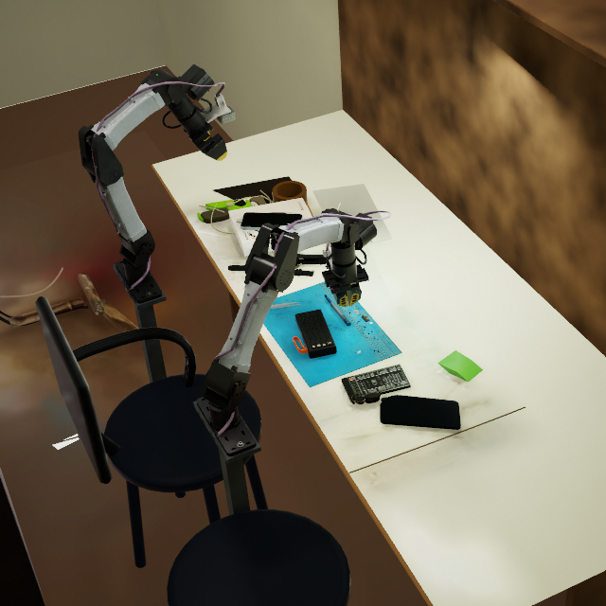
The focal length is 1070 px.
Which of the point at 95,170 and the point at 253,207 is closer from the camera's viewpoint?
the point at 95,170

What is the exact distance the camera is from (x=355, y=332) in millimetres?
2636

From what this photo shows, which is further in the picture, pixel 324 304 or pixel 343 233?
pixel 324 304

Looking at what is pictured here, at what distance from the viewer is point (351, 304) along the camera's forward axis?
2.65m

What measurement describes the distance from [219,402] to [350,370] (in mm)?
350

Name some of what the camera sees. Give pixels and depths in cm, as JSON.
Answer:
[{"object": "green angular block", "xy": [452, 361], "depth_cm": 250.8}, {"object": "brown tape roll", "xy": [282, 194], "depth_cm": 313.3}, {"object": "black phone", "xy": [427, 411], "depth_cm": 238.9}, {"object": "black rectangular board", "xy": [355, 386], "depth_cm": 247.5}]

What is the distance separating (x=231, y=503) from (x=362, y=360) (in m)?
0.46

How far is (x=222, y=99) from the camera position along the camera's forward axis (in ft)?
9.01

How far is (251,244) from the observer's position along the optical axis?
2.88 m

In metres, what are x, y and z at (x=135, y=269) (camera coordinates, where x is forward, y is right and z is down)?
(2.808, -0.439, -0.088)

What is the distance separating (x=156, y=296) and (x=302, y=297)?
1.257 feet

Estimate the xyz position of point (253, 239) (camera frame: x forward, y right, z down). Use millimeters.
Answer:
(2886, -134, -172)

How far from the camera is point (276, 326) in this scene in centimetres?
267.6

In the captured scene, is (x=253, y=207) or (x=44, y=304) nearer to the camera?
(x=44, y=304)

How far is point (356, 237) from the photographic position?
8.182ft

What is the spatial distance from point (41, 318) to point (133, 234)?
334 millimetres

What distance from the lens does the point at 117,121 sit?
8.416 ft

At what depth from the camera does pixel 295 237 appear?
228.9 centimetres
